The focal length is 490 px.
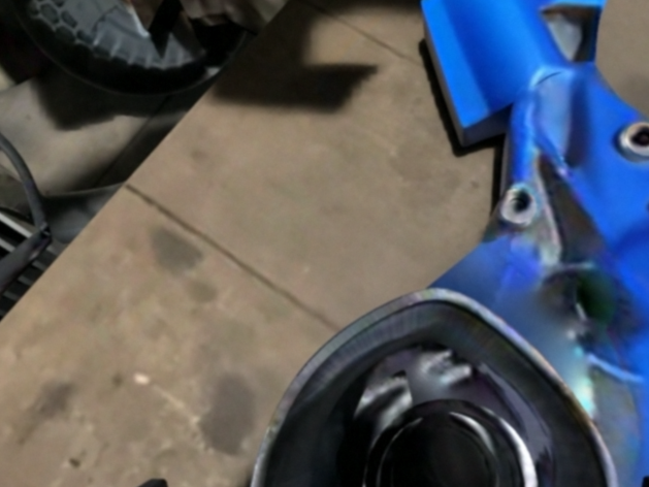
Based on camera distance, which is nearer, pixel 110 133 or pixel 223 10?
pixel 223 10

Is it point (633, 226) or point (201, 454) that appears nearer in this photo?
point (633, 226)

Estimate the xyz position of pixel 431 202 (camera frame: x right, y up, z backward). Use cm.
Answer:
(5.1, 1.9, -22.5)

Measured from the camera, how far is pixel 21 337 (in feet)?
0.765

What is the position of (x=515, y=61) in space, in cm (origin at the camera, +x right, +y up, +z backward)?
(7.6, 7.1, -18.9)

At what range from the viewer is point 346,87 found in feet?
0.837

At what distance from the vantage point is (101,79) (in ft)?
1.563

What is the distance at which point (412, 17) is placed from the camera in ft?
0.869

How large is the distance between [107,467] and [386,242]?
14.6cm

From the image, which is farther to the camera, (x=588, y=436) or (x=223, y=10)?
(x=223, y=10)

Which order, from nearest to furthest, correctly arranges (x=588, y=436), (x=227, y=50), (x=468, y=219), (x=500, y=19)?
(x=588, y=436) < (x=500, y=19) < (x=468, y=219) < (x=227, y=50)

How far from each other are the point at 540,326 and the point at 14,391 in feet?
0.705

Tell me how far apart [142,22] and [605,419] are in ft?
1.388

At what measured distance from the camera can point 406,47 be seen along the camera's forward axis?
0.258m

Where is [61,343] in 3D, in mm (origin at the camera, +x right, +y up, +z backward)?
(-111, -44, -229)

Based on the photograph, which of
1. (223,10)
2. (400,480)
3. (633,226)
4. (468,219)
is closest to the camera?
(400,480)

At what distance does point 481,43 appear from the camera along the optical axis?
20.3 centimetres

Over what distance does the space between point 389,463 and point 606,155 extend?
0.123 metres

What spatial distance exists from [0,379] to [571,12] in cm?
28.4

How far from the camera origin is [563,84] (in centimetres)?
18.2

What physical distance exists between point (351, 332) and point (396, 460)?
1.99 inches

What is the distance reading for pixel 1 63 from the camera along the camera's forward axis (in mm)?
548

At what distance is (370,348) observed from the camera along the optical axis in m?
0.112
